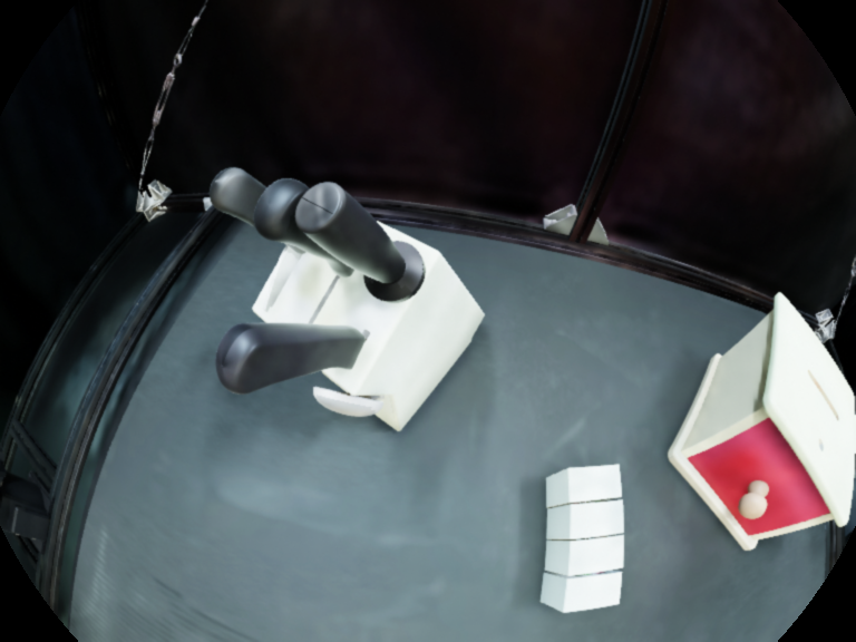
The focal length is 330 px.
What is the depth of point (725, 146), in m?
0.194
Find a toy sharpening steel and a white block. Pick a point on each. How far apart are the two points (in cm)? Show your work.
Toy sharpening steel: at (321, 206), depth ≈ 7.1 cm
White block: at (587, 526), depth ≈ 14.5 cm
Difference across the image ≈ 18.5 cm
Depth difference = 14.5 - 7.1 = 7.4 cm
Distance = √(difference across the image² + depth difference²) = √(18.5² + 7.4²) = 19.9 cm
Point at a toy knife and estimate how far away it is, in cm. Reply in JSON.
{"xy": [246, 360], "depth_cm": 6.9}
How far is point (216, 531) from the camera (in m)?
0.159
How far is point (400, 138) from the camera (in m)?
0.282
